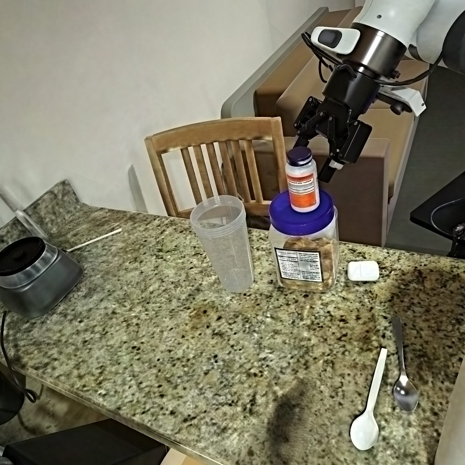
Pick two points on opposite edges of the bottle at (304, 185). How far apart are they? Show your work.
True size ≈ 5.0 cm
Edge pixels: (288, 188), (318, 184)
Apparent size = √((318 − 288)² + (188 − 184)²) = 30 px
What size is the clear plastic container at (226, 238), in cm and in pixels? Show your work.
True size ≈ 19.6 cm
Edge pixels: (208, 198), (251, 284)
Apparent size = √((251 − 208)² + (284 − 198)²) = 96 px
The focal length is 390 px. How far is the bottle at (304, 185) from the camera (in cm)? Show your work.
Distance = focal length × true size / apparent size = 390 × 5.0 / 30 = 65.0 cm
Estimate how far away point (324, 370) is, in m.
0.63
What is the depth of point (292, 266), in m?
0.72
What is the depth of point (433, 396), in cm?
56.3
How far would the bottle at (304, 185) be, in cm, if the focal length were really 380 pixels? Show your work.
Distance = focal length × true size / apparent size = 380 × 5.0 / 30 = 63.3 cm
